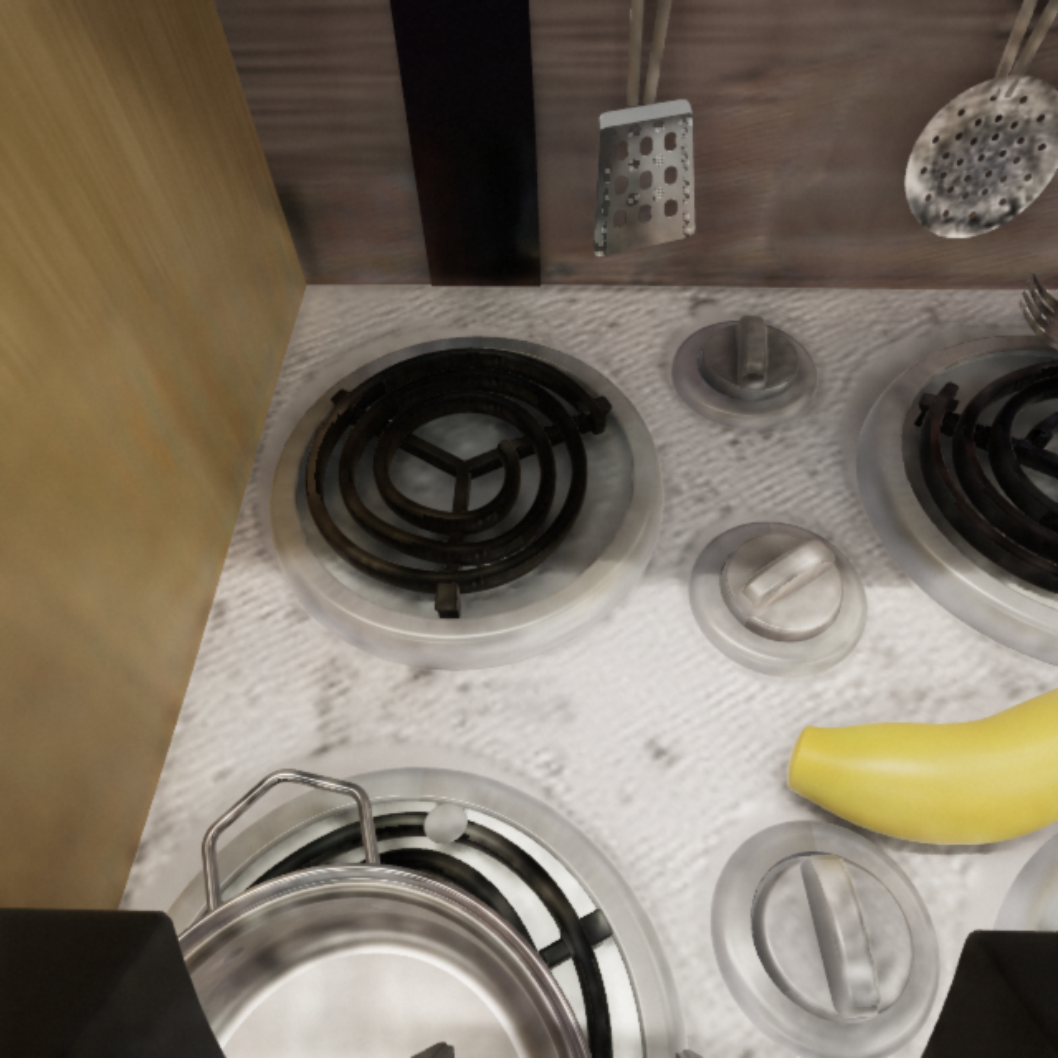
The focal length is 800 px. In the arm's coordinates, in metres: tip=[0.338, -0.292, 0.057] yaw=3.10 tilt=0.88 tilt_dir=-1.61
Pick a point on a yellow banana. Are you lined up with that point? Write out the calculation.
Yellow banana: at (981, 776)
Where the gripper would land if lowered vertically: below the picture
Offset right in the picture ≈ 0.098 m
Offset up in the picture ≈ 0.060 m
Picture right, in the arm's axes = (cos(yaw), sin(yaw)) = (cos(3.10), sin(3.10)) = (-0.999, 0.042)
Picture up, in the arm's axes = (-sin(yaw), cos(yaw)) = (-0.042, -0.999)
Move = offset right · picture right + offset up · picture up = 0.098 · (-0.999, 0.042) + 0.060 · (-0.042, -0.999) = (-0.100, -0.056) m
New position = tip + move = (0.338, -0.292) + (-0.100, -0.056) = (0.238, -0.348) m
Distance to move = √((-0.100)² + (-0.056)²) = 0.115 m
Lined up (within 0.02 m)? 0.115 ≥ 0.02, so no
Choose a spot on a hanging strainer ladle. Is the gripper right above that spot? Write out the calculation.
Hanging strainer ladle: at (1017, 199)
Where the gripper would land if lowered vertically: below the picture
Offset right in the picture ≈ 0.144 m
Offset up in the picture ≈ 0.236 m
Picture right, in the arm's axes = (cos(yaw), sin(yaw)) = (cos(3.10), sin(3.10)) = (-0.999, 0.042)
Picture up, in the arm's axes = (-sin(yaw), cos(yaw)) = (-0.042, -0.999)
Move = offset right · picture right + offset up · picture up = 0.144 · (-0.999, 0.042) + 0.236 · (-0.042, -0.999) = (-0.154, -0.230) m
New position = tip + move = (0.338, -0.292) + (-0.154, -0.230) = (0.184, -0.522) m
Distance to move = √((-0.154)² + (-0.230)²) = 0.277 m
Lined up (within 0.02 m)? 0.277 ≥ 0.02, so no
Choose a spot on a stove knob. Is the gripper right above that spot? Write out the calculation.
Stove knob: at (847, 959)
Where the gripper would land if lowered vertically: below the picture
Offset right in the picture ≈ 0.062 m
Offset up in the picture ≈ 0.022 m
Picture right, in the arm's axes = (cos(yaw), sin(yaw)) = (cos(3.10), sin(3.10)) = (-0.999, 0.042)
Picture up, in the arm's axes = (-sin(yaw), cos(yaw)) = (-0.042, -0.999)
Move = offset right · picture right + offset up · picture up = 0.062 · (-0.999, 0.042) + 0.022 · (-0.042, -0.999) = (-0.063, -0.019) m
New position = tip + move = (0.338, -0.292) + (-0.063, -0.019) = (0.275, -0.311) m
Distance to move = √((-0.063)² + (-0.019)²) = 0.066 m
Lined up (within 0.02 m)? 0.066 ≥ 0.02, so no
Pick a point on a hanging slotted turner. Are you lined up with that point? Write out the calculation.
Hanging slotted turner: at (657, 162)
Where the gripper would land if lowered vertically: below the picture
Offset right in the picture ≈ 0.027 m
Offset up in the picture ≈ 0.233 m
Picture right, in the arm's axes = (cos(yaw), sin(yaw)) = (cos(3.10), sin(3.10)) = (-0.999, 0.042)
Picture up, in the arm's axes = (-sin(yaw), cos(yaw)) = (-0.042, -0.999)
Move = offset right · picture right + offset up · picture up = 0.027 · (-0.999, 0.042) + 0.233 · (-0.042, -0.999) = (-0.037, -0.232) m
New position = tip + move = (0.338, -0.292) + (-0.037, -0.232) = (0.301, -0.524) m
Distance to move = √((-0.037)² + (-0.232)²) = 0.235 m
Lined up (within 0.02 m)? 0.235 ≥ 0.02, so no
